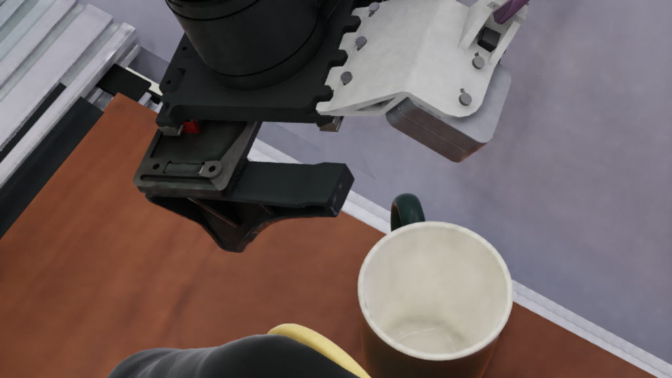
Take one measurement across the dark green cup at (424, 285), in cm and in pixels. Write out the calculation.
True size ~ 8.6 cm
Edge pixels: (357, 285), (512, 285)
Size in the image = 512 - 357 = 155 px
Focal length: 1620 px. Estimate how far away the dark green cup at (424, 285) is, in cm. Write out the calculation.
Distance = focal length * true size / size in the image = 1620 * 8.6 / 155 = 89.9 cm
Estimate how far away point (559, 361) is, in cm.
99.8
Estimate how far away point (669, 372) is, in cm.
105.7
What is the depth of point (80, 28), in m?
1.114
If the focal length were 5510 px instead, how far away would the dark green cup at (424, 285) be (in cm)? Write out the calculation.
Distance = focal length * true size / size in the image = 5510 * 8.6 / 155 = 305.7 cm
